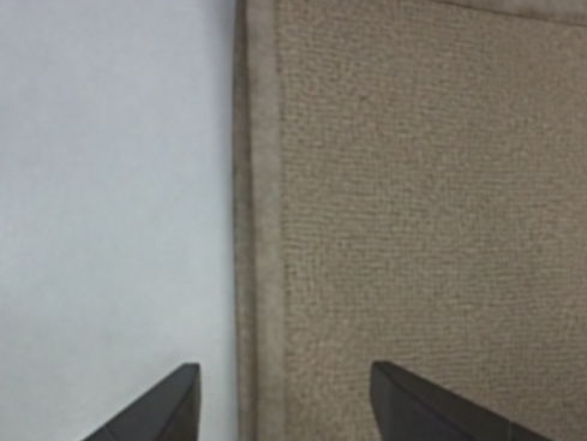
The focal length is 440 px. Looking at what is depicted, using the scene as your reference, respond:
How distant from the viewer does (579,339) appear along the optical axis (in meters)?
0.172

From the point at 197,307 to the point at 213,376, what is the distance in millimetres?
23

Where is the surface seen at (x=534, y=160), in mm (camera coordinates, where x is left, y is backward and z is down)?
(-87, -173, -22)

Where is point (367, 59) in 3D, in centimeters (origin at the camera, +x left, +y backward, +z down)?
(-2.4, -15.4, -5.4)

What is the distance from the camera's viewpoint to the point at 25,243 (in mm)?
126

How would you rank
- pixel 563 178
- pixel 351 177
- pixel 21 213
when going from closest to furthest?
pixel 21 213 < pixel 351 177 < pixel 563 178

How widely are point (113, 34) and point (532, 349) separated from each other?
0.180 meters

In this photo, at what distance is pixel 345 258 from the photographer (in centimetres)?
14.7

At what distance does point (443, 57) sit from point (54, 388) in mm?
170

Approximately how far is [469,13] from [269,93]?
81 millimetres

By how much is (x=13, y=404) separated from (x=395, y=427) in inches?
4.29

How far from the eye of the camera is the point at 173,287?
0.454ft

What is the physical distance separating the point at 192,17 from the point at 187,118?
0.116ft

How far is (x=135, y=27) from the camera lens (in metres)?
0.142

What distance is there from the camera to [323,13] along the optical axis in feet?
0.488

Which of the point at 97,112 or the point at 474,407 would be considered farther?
the point at 97,112

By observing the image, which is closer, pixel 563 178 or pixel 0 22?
pixel 0 22

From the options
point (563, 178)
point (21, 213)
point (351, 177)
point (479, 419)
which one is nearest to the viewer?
point (479, 419)

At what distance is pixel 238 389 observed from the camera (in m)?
0.139

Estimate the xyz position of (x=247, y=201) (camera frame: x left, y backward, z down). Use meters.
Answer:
(0.016, -0.144, -0.006)

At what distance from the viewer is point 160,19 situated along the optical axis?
0.145 m

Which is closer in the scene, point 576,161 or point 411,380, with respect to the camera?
point 411,380

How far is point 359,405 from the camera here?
0.474 feet
